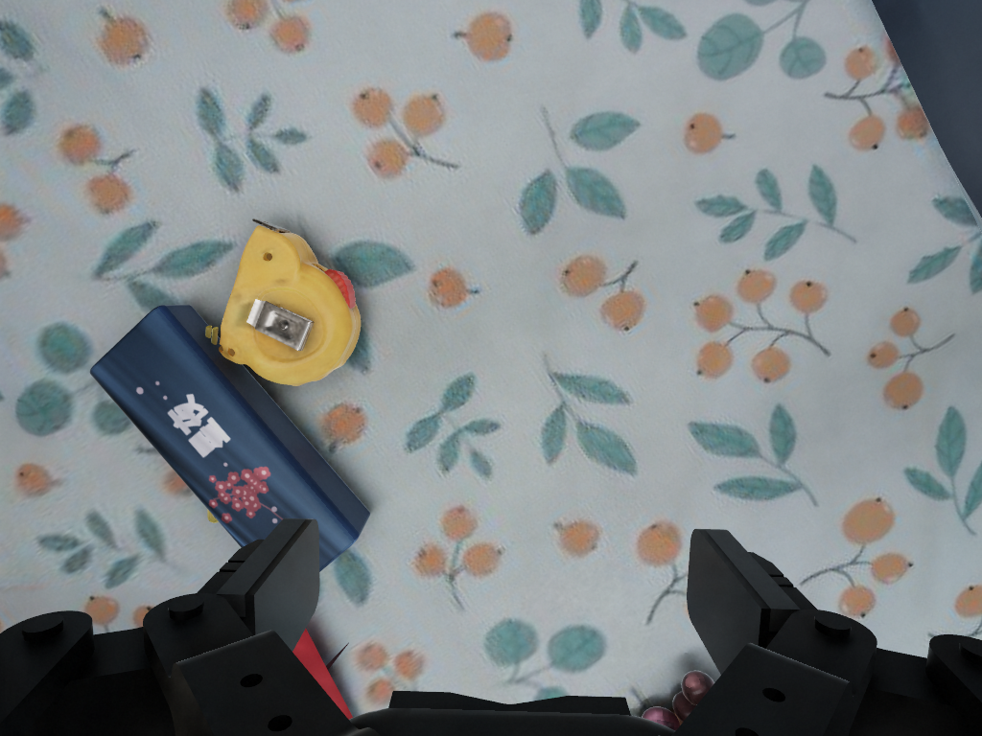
Q1. Would the dark blue box at [245, 435] remain out ahead of the end effector after it moves 10 in forward?
A1. no

Q2. Would the yellow tape measure at [272, 296] remain out ahead of the end effector after it moves 5 in forward?
A2. yes

Q3. Would pixel [879, 642] remain out ahead of the end effector after it moves 3 in forward?
A3. yes

Q4. Would pixel [353, 353] remain out ahead of the end effector after it moves 4 in forward?
A4. yes

Q5. Would pixel [195, 356] remain out ahead of the end effector after it moves 10 in forward?
A5. no

Q6. Pixel [879, 642] sits on which side of the fingers, left or right?
A6. right

Q7. vertical offset, wrist-cam image, gripper line to the yellow tape measure at [272, 296]
A7. up by 2.2 in

